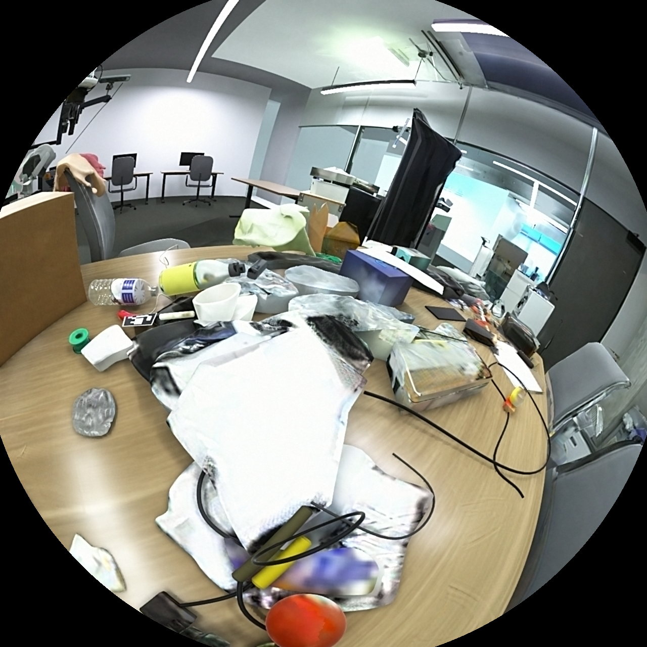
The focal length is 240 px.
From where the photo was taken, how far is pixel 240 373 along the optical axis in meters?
0.297

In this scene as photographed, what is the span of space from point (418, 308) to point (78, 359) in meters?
0.982

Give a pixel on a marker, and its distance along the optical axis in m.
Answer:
[299,519], 0.189 m

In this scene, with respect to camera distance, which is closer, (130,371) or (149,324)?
(130,371)

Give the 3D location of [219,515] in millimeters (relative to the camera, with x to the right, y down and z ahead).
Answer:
(-117, 216, 185)

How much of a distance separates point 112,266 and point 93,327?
30.6 centimetres

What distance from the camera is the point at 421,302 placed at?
88.9 cm

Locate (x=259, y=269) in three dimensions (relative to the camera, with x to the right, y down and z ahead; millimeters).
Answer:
(-126, -107, 446)

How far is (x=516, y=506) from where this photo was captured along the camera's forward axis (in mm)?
243

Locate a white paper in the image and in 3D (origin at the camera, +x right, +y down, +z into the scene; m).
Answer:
[507,356], at (0.725, 0.128, 0.725)

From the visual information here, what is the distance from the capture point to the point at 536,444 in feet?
1.266

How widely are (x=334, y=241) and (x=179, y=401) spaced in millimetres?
837

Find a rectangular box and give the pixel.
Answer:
(411, 371)

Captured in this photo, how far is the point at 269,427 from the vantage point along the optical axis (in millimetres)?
260

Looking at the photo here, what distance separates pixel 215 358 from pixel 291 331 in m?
0.129

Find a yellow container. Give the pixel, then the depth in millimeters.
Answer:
[198,277], 430 millimeters

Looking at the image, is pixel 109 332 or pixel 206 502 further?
pixel 109 332

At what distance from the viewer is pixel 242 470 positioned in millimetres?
219

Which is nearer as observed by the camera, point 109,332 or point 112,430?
point 112,430

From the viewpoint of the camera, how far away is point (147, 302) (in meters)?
0.435

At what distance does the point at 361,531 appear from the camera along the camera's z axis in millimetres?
205
